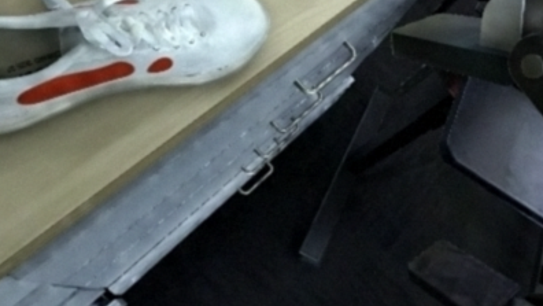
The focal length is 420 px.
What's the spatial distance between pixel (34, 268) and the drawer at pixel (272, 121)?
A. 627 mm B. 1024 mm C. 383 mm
C
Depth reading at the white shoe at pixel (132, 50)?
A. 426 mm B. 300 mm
B
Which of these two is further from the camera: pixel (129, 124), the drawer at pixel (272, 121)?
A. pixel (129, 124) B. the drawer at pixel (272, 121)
B
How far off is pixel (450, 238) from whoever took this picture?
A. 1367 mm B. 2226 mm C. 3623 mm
A
